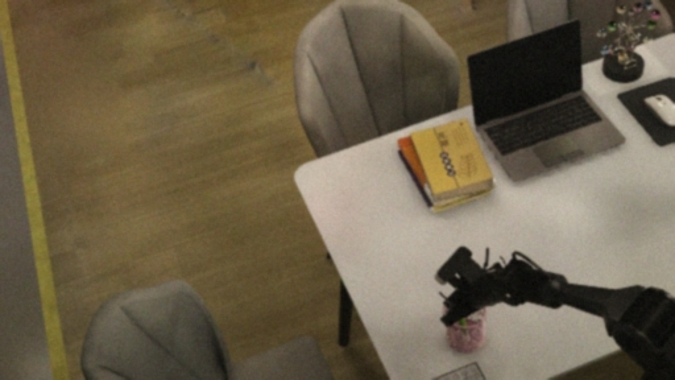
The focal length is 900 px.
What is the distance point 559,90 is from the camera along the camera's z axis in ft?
7.279

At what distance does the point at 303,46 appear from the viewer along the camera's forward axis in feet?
7.558

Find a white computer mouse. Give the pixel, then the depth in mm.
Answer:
[665,104], 2148 mm

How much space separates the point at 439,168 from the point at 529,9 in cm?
61.9

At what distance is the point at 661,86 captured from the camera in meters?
2.228

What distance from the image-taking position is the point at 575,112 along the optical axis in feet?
7.180

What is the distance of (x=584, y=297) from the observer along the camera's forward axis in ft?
4.547

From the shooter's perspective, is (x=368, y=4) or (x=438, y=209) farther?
(x=368, y=4)

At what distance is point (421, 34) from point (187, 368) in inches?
41.49

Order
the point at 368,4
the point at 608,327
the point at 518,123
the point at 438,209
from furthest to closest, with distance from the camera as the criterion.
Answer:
the point at 368,4
the point at 518,123
the point at 438,209
the point at 608,327

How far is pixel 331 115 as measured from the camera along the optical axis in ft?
7.876

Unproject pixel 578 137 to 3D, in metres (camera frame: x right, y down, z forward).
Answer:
(0.573, -0.124, 2.133)

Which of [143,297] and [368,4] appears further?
[368,4]

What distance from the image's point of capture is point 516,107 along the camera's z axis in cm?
220.4

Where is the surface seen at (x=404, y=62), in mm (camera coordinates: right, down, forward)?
(181, -345, 2431)

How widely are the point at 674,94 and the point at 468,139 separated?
545 mm

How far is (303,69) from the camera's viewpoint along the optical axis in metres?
2.298

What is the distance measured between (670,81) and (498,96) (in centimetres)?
44.7

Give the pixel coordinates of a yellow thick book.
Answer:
(440, 148)
